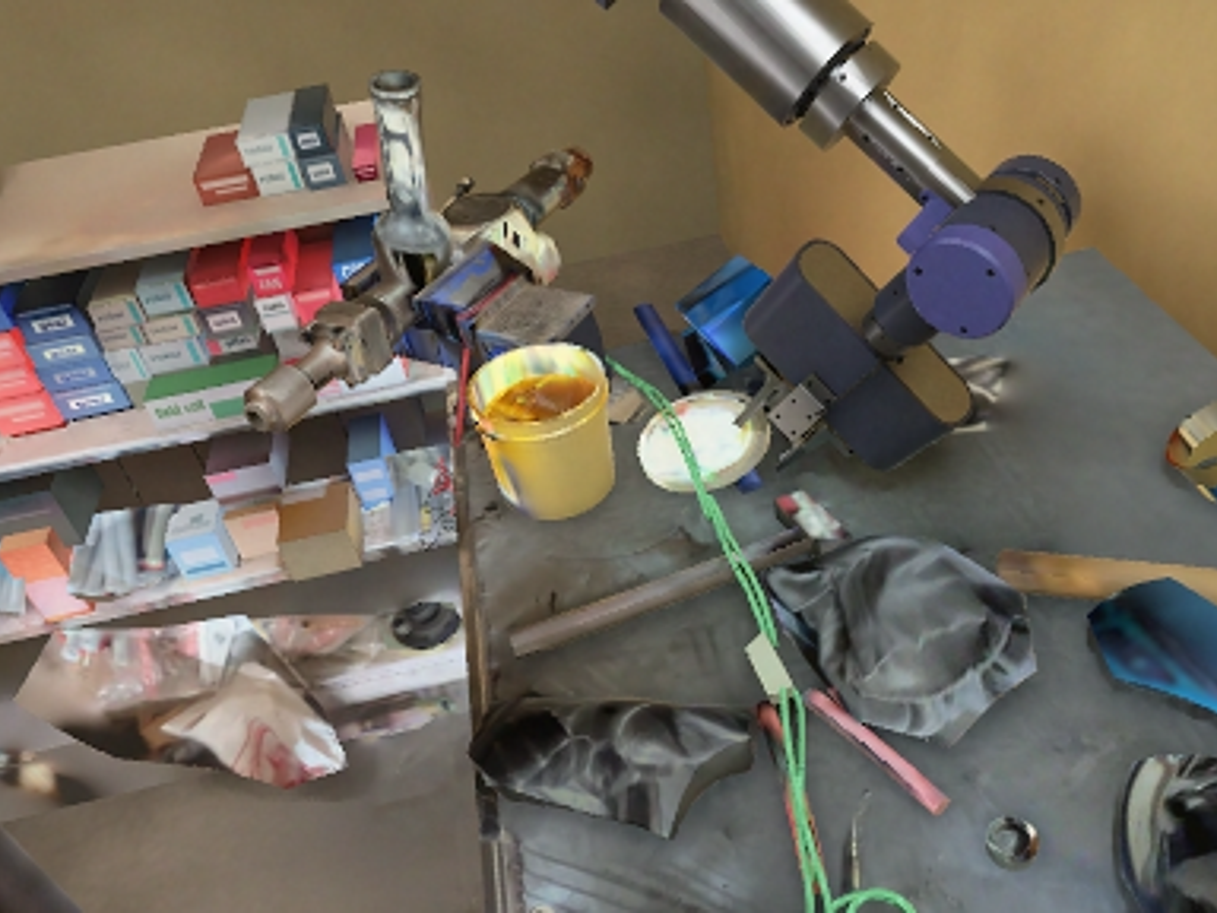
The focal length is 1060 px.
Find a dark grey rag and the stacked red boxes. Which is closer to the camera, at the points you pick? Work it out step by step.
Dark grey rag: pixel (556, 768), depth ≈ 64.9 cm
Stacked red boxes: pixel (14, 385), depth ≈ 148.9 cm
Depths: 64.9 < 148.9
Answer: dark grey rag
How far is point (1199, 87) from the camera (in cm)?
92.4
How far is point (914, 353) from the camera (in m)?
0.721
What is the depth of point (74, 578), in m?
1.613
